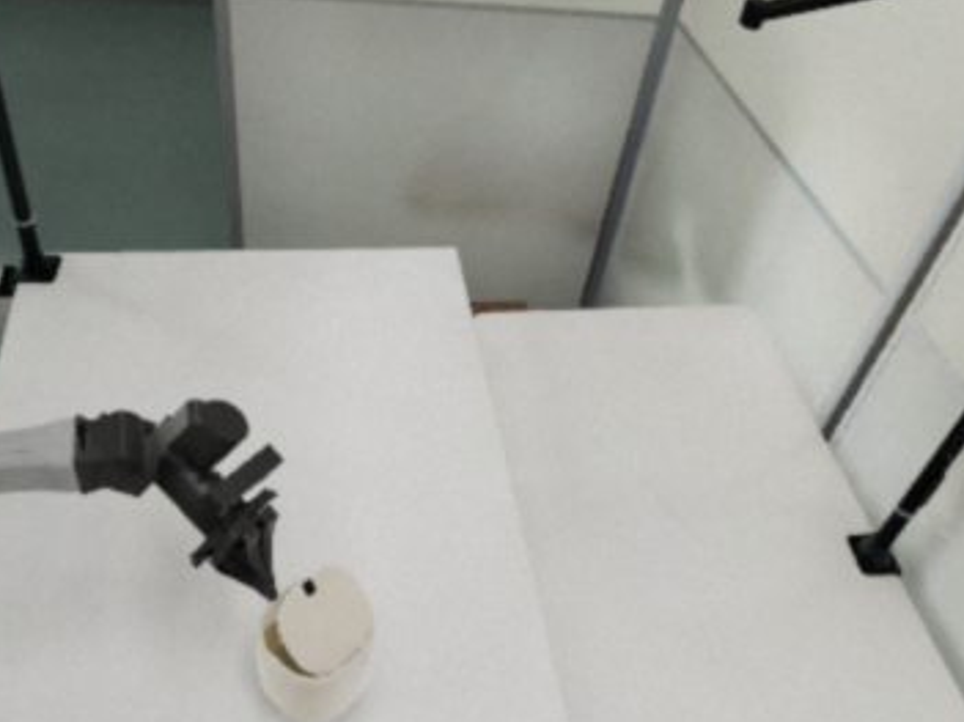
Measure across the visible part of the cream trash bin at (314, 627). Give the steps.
Actual size ≈ 16.2 cm
Opposite edges: (263, 683), (371, 612)
Size in pixels = √((371 - 263)² + (683 - 612)²) = 129 px
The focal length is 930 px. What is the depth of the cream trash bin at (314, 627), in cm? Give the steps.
Depth = focal length × actual size / size in pixels = 930 × 16.2 / 129 = 116.8 cm
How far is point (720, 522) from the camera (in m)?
1.537
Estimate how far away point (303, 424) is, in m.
1.536
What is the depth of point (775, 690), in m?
1.337
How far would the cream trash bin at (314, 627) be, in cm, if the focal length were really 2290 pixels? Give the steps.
Depth = focal length × actual size / size in pixels = 2290 × 16.2 / 129 = 287.6 cm
